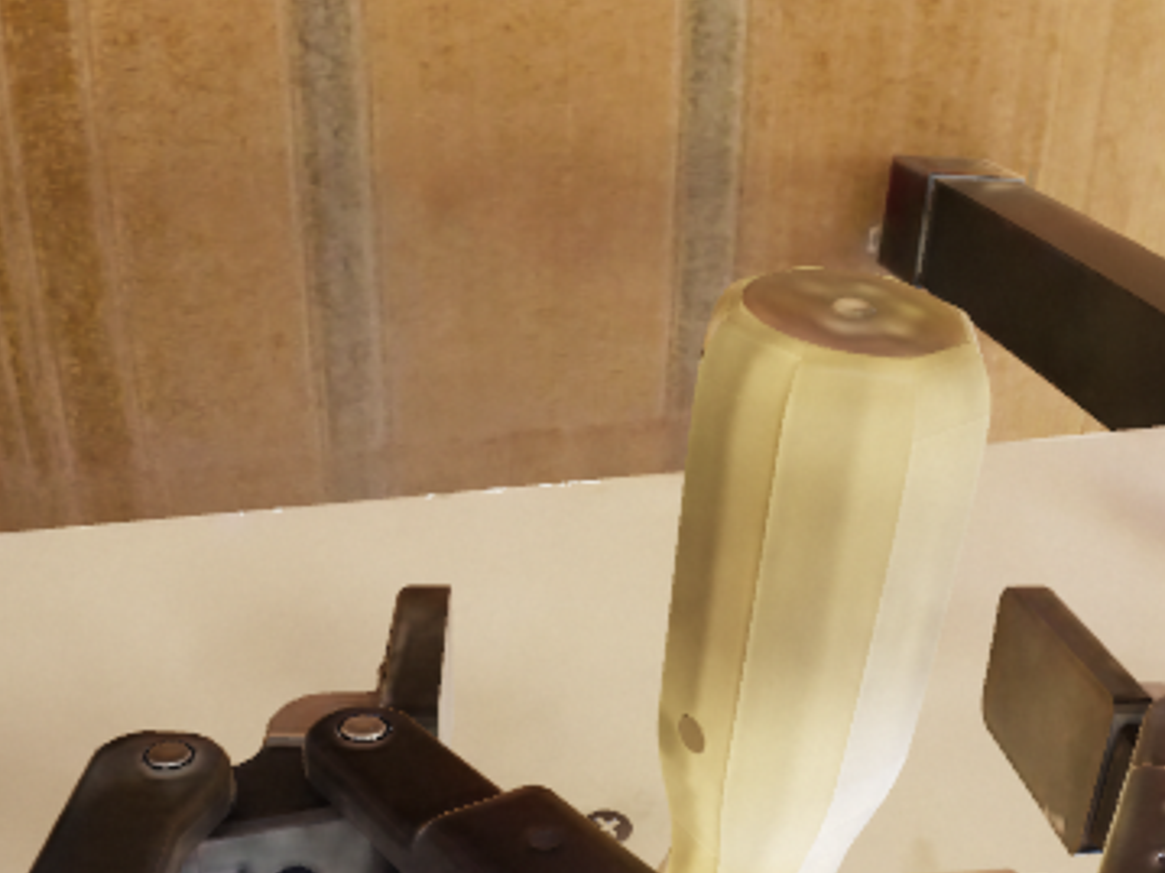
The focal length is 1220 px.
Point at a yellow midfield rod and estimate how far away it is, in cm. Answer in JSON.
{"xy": [838, 589], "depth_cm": 13.6}
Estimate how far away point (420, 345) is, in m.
1.031
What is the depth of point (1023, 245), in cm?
86.5
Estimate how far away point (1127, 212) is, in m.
1.121
